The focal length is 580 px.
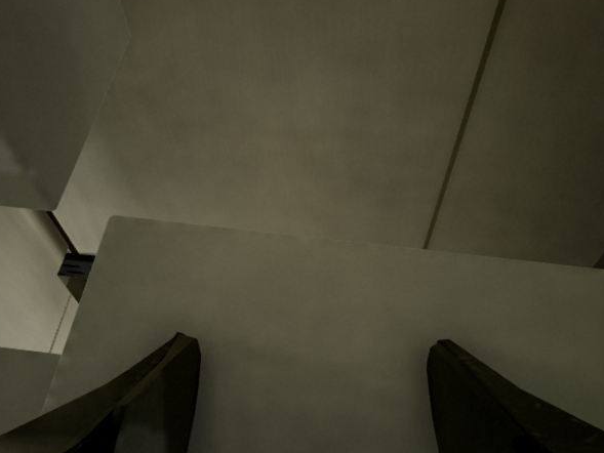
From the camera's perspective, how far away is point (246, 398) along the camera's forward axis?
0.480ft

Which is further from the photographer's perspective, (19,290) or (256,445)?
(19,290)

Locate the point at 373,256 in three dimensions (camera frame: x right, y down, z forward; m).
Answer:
(0.021, 0.009, 0.167)

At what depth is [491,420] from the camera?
9.5 centimetres

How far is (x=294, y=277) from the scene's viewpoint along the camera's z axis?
0.163 meters

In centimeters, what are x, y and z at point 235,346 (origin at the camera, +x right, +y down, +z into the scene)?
(-1.8, 3.2, 15.3)

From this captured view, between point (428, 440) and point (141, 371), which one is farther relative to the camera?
point (428, 440)

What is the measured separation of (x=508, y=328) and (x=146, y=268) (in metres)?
0.102

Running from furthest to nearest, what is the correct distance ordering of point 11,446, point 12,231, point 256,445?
point 12,231 > point 256,445 > point 11,446

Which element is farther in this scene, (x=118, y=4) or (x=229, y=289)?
(x=118, y=4)

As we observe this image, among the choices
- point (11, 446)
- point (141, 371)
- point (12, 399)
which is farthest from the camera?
point (12, 399)

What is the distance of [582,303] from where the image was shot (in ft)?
0.523

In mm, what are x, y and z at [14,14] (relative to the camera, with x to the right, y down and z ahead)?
(-78, -58, 157)

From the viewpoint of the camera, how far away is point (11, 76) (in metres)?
0.158

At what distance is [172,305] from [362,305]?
0.172ft

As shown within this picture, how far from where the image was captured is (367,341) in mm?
154

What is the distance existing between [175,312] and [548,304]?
102mm

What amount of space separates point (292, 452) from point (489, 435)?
58 millimetres

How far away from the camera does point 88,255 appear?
513 mm

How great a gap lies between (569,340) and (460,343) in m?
0.029

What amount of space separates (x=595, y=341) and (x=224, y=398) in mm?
99

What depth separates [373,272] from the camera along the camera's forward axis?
0.164m

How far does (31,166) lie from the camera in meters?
0.172
